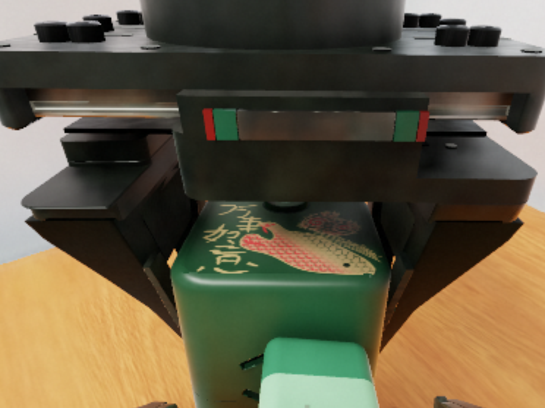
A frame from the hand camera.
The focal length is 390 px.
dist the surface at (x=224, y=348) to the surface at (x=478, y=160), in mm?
76 mm
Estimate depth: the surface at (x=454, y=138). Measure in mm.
96 mm
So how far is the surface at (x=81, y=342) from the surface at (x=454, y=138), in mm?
265 mm
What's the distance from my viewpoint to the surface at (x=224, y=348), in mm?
100 mm
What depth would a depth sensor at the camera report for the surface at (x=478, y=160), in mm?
81 mm
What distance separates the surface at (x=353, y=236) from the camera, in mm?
109 mm
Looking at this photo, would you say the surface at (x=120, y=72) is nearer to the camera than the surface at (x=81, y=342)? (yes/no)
yes
